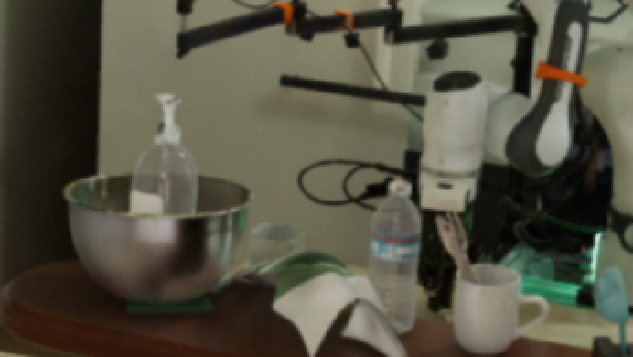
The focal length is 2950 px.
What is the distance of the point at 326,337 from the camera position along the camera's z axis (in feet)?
12.602

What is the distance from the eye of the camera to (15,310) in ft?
12.790

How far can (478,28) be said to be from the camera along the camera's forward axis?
470.8cm

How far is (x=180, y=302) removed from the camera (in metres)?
3.906

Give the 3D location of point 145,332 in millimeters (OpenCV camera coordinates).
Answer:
(-222, 199, 3827)

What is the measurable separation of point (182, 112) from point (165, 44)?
150 mm

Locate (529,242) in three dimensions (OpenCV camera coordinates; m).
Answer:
(0.341, 0.102, 4.730)

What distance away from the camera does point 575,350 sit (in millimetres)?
3842

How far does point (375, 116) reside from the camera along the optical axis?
20.130 ft

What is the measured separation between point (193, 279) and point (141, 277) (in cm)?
6.8

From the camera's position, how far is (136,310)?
3883 mm

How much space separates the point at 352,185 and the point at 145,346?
95.43 inches

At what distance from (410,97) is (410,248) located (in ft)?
7.382

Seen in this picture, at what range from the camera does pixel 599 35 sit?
5.958 m

